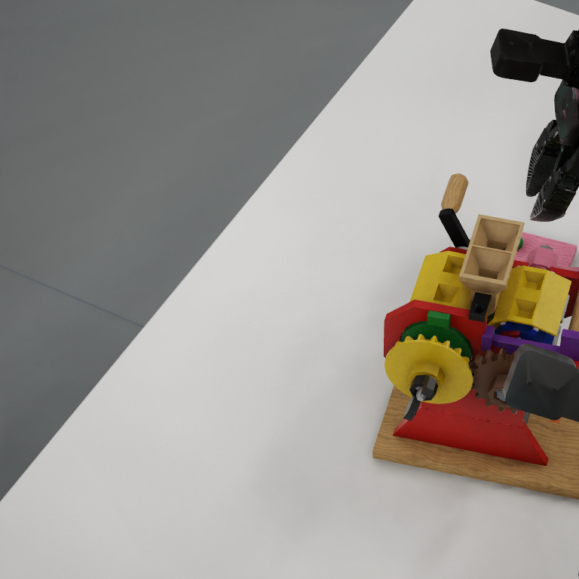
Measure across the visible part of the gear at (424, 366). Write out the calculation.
Physical span: about 8.7 cm
Edges: (387, 353), (471, 384)
Span in the image = sqrt((471 - 387)^2 + (384 - 353)^2) = 90 px
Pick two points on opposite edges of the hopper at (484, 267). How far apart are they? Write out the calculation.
Physical span: about 4.7 cm
Edges: (463, 261), (509, 274)
Span in the image = sqrt((509 - 463)^2 + (274 - 261)^2) = 48 px
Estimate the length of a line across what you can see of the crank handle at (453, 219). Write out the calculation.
Physical span: about 7.4 cm
Edges: (453, 174), (454, 245)
Span in the image = sqrt((454 - 453)^2 + (245 - 174)^2) = 71 px
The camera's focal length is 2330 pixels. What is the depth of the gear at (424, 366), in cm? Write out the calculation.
Depth = focal length * physical span / span in the image = 2330 * 8.7 / 90 = 225.2 cm
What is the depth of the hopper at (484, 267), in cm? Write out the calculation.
Depth = focal length * physical span / span in the image = 2330 * 4.7 / 48 = 228.1 cm
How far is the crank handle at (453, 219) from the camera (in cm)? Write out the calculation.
Depth = focal length * physical span / span in the image = 2330 * 7.4 / 71 = 242.8 cm
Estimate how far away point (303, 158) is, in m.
2.704
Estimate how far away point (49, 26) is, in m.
4.099
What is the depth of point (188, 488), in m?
2.364
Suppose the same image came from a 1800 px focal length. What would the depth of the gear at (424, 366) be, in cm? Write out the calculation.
Depth = focal length * physical span / span in the image = 1800 * 8.7 / 90 = 174.0 cm
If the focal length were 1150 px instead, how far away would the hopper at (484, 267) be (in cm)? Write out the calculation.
Depth = focal length * physical span / span in the image = 1150 * 4.7 / 48 = 112.6 cm
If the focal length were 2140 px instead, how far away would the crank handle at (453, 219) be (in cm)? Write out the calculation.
Depth = focal length * physical span / span in the image = 2140 * 7.4 / 71 = 223.0 cm
